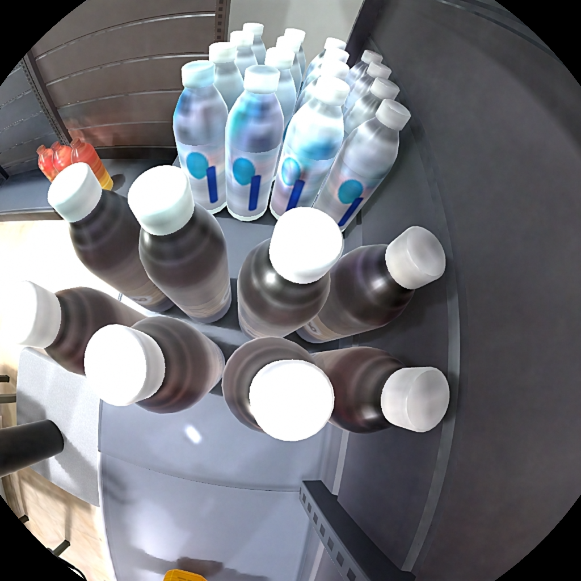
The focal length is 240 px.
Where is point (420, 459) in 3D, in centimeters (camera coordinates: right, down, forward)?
(8.8, 11.4, 12.1)

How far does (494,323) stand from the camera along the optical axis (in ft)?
0.320

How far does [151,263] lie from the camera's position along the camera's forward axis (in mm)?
133

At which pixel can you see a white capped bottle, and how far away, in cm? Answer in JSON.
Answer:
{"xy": [362, 159], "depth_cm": 21.7}

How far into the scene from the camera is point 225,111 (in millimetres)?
194

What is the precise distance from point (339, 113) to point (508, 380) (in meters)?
0.245

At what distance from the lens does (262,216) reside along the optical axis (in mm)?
350

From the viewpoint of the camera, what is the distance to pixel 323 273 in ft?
0.372

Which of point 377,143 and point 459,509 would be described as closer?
point 459,509

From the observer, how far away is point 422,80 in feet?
0.543

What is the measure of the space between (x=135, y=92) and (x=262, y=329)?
105.3 centimetres

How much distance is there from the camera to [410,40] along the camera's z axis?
0.565 feet

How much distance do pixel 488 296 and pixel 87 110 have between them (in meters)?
1.368

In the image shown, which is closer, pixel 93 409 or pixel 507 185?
pixel 507 185

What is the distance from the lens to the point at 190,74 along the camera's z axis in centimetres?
13.8

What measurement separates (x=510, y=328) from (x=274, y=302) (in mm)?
130

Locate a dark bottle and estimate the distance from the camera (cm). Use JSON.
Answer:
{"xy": [151, 349], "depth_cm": 8.5}

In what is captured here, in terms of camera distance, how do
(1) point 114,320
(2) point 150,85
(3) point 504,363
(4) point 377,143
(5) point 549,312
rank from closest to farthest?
(5) point 549,312, (3) point 504,363, (1) point 114,320, (4) point 377,143, (2) point 150,85

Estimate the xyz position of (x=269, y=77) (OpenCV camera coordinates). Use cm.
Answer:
(-1.8, -17.5, 14.7)
